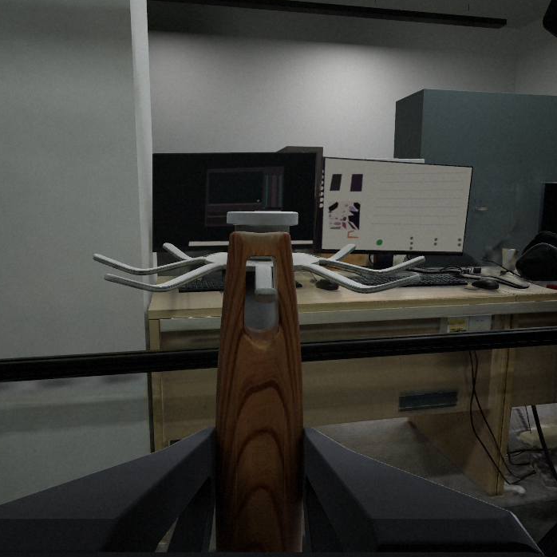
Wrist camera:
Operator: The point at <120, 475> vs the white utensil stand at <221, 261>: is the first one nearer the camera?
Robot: yes
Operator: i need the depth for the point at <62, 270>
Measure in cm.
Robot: roughly 120.5 cm
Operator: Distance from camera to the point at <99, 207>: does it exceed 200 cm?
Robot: no
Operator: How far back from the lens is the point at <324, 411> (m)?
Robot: roughly 1.503 m
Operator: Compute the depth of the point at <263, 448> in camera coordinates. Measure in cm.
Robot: roughly 11.5 cm
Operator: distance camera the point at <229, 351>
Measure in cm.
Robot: roughly 11.7 cm
